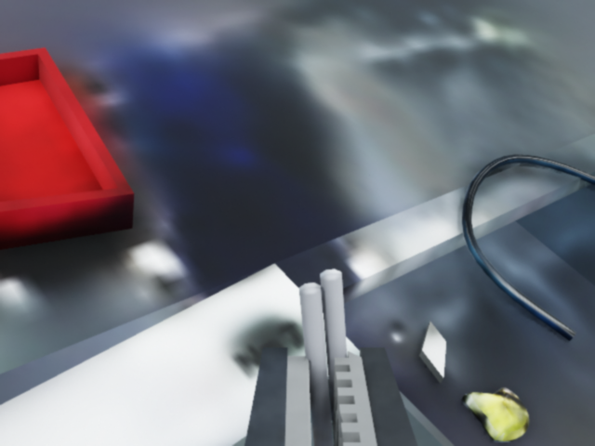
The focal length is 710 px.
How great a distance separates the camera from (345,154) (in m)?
0.612

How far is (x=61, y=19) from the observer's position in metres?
0.667

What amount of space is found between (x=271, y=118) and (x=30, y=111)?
0.200 m

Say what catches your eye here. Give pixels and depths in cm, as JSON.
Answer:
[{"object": "flat white block", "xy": [434, 341], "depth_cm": 46.3}, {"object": "yellow scrap", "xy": [502, 403], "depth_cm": 43.3}]

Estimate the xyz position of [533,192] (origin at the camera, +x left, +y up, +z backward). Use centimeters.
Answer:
(-20.6, 2.6, -62.0)

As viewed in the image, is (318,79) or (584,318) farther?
(318,79)

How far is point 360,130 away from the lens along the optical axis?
0.647 m

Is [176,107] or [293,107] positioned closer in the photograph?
[176,107]

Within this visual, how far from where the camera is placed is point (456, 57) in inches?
31.95

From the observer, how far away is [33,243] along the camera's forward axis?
45.3 cm

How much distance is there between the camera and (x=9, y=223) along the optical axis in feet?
1.424

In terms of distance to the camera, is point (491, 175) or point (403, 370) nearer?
point (403, 370)

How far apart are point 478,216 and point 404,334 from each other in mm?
151

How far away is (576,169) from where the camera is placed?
656 mm

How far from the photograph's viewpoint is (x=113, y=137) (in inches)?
21.85

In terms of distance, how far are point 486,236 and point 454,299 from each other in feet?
0.289

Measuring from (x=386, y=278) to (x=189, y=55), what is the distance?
1.005 ft

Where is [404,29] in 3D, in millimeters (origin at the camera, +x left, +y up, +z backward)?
(-127, 228, -835)
